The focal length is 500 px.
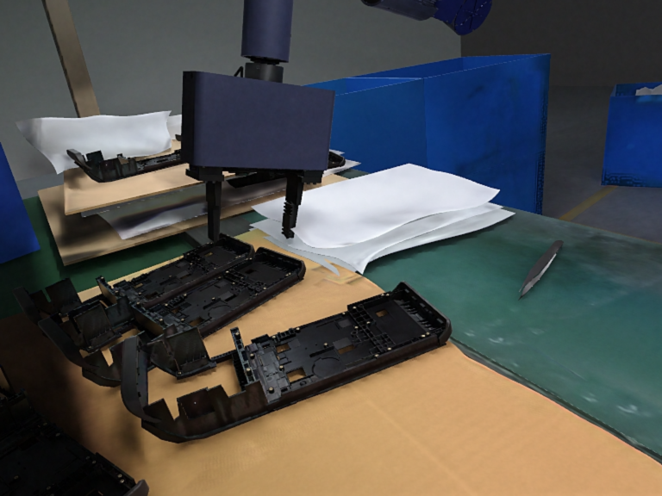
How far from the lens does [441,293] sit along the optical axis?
44.2cm

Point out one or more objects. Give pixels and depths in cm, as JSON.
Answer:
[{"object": "metal tweezers", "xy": [532, 277], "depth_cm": 42.9}, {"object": "black plastic housing", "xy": [202, 303], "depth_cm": 46.2}, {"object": "white sheet", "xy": [318, 222], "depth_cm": 56.0}, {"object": "cardboard sheet", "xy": [94, 237], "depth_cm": 67.7}]

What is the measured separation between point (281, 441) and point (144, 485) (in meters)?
0.08

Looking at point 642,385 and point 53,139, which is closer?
point 642,385

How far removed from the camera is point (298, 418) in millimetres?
313

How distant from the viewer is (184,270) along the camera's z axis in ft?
1.76

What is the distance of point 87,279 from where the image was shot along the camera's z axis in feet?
1.96

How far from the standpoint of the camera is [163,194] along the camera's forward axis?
0.71m

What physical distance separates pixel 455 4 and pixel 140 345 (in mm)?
582

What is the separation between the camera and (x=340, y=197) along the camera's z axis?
0.65 meters

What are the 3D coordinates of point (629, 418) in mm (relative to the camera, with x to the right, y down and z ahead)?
(171, 98, 287)

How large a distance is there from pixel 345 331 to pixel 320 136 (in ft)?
0.75

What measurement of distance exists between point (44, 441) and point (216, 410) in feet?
0.39

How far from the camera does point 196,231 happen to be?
66.5cm

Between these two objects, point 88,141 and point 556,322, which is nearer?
point 556,322

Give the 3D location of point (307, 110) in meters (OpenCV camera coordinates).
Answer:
(-0.024, -0.138, 0.504)

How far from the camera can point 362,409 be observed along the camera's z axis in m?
0.31

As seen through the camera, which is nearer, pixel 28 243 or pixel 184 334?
pixel 184 334
